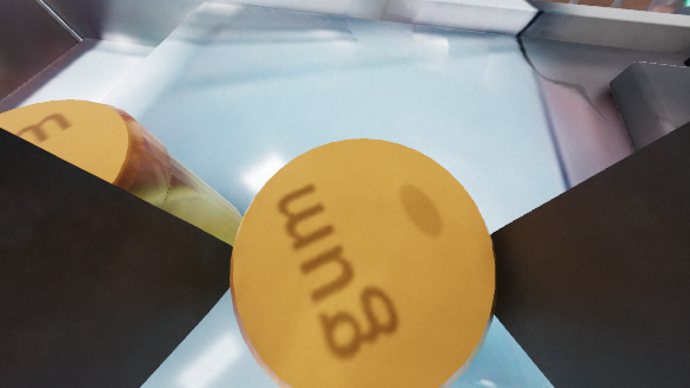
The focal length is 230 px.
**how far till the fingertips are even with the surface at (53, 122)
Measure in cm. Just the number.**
0.9

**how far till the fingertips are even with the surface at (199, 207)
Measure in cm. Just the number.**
2.6

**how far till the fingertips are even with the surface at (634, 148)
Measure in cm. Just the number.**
10.7

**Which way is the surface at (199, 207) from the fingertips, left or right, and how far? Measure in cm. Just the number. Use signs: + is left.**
6.5

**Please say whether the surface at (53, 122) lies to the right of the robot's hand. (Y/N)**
N

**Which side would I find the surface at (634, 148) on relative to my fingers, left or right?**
right

